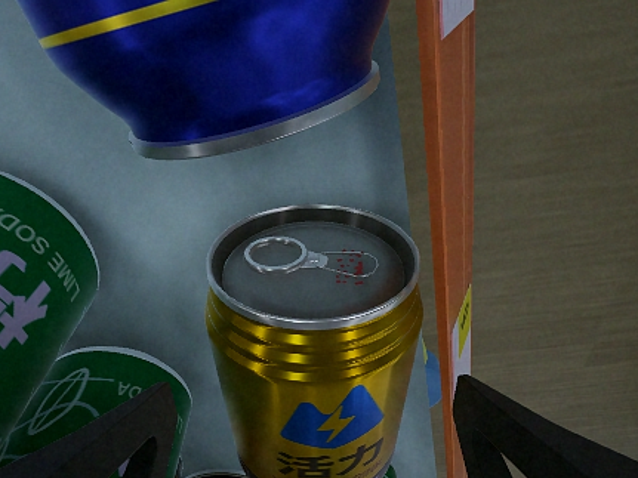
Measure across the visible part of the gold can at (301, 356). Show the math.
Real size ≈ 5.4 cm
Endpoints: (213, 356), (414, 356)
Size in the image = 414 - 213 = 201 px
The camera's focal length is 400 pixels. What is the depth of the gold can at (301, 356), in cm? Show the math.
Depth = focal length · real size / size in the image = 400 · 5.4 / 201 = 10.7 cm
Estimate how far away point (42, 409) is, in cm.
14.6
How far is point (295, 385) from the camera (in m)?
0.10
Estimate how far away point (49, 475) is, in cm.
6.5
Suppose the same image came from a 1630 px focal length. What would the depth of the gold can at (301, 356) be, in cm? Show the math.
Depth = focal length · real size / size in the image = 1630 · 5.4 / 201 = 43.8 cm
